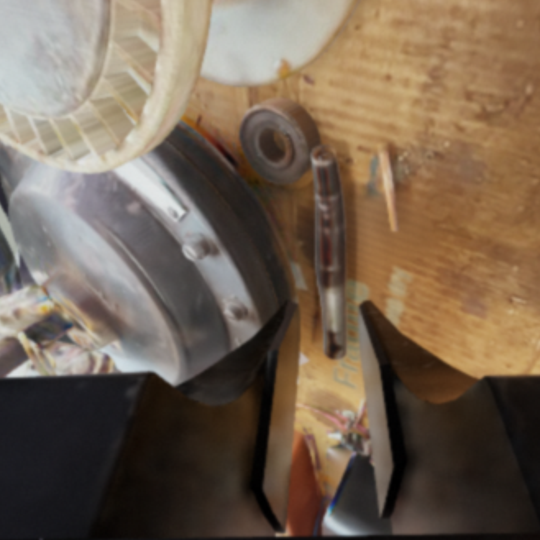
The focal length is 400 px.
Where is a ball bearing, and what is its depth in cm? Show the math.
Pixel: (296, 128)
Opposite edges: (261, 102), (299, 178)
Apparent size = sqrt((299 - 261)^2 + (178 - 102)^2) = 85 px
True size: about 3.5 cm
Depth = focal length * true size / apparent size = 400 * 3.5 / 85 = 16.5 cm
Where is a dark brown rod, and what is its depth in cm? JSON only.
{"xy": [332, 210], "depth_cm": 17.1}
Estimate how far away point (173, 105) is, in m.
0.080
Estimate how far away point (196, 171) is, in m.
0.157
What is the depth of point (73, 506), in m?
0.028
